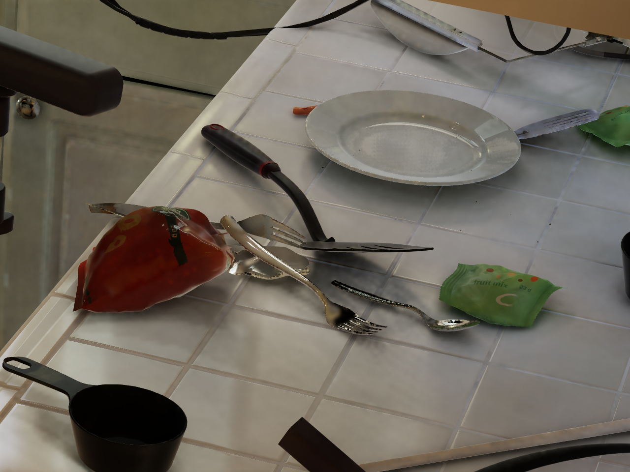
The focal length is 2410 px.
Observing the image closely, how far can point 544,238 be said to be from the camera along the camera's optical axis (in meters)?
2.211

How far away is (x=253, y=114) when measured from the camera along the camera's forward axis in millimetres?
2392

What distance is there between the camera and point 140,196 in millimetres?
2203

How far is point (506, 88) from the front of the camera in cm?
251.5

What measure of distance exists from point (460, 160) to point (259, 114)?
0.213 metres

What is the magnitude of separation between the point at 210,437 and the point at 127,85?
3.817 ft

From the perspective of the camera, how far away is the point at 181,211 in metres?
2.043

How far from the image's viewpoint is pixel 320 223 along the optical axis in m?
2.192

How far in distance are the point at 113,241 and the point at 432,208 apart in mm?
367

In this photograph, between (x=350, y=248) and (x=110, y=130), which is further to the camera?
(x=110, y=130)

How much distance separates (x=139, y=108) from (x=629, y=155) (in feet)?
2.541

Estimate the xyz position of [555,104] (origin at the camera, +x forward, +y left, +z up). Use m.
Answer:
(2.491, -0.249, 0.136)

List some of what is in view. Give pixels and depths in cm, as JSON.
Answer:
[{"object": "metal fork", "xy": [343, 314], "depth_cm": 203.4}, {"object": "grey slotted turner", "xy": [522, 132], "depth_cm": 239.7}, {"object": "green snack pack", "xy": [483, 295], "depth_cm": 206.1}, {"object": "red snack bag", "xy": [161, 261], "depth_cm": 198.3}, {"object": "white plate", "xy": [386, 146], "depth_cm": 233.5}, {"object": "metal spoon", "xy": [432, 322], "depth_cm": 204.2}]

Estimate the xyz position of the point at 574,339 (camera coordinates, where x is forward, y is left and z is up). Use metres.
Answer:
(2.044, -0.220, -0.088)

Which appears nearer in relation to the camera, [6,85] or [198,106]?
[6,85]

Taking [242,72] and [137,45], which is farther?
[137,45]

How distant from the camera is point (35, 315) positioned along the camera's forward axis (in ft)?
6.523

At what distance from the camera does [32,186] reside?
303.6 cm
